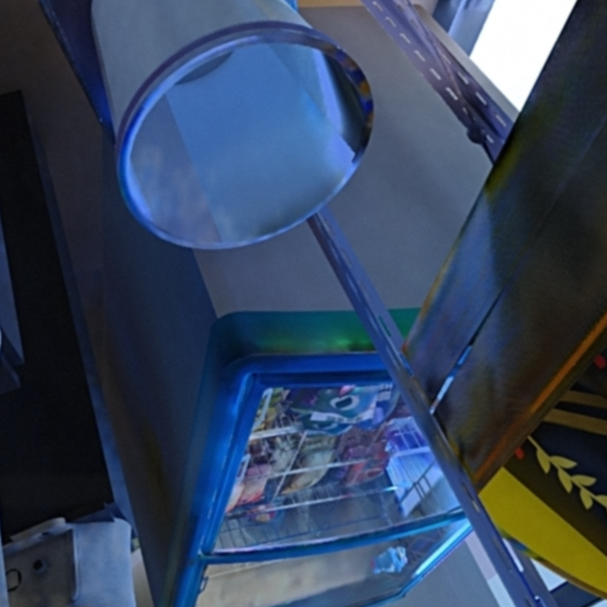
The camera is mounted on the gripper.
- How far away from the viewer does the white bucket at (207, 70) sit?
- approx. 80 cm
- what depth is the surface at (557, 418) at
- approx. 51 cm
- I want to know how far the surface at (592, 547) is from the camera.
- approx. 61 cm
